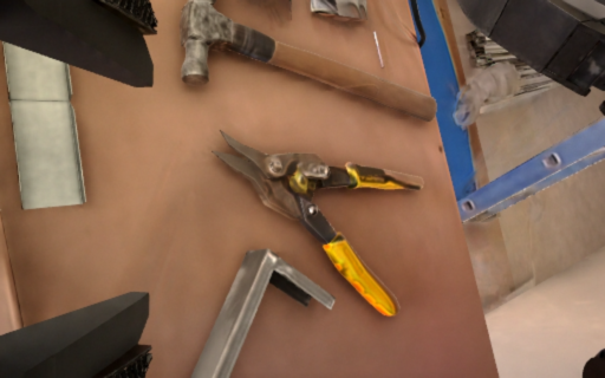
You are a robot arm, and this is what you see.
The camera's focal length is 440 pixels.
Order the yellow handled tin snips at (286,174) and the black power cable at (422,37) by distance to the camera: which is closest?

the yellow handled tin snips

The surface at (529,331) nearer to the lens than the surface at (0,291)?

no

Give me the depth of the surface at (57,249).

11.3 inches

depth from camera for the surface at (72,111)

11.7 inches

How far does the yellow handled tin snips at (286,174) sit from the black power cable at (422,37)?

11.1 inches

